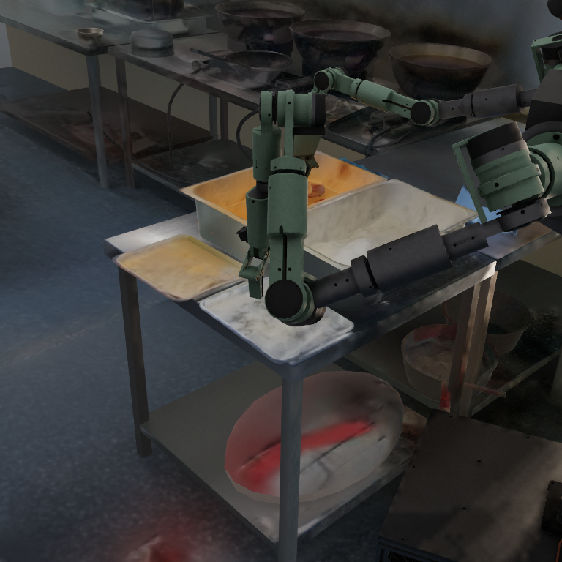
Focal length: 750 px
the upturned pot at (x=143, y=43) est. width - 0.21 m
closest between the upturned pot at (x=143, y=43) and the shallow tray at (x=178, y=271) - the shallow tray
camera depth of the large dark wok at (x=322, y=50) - 3.32 m
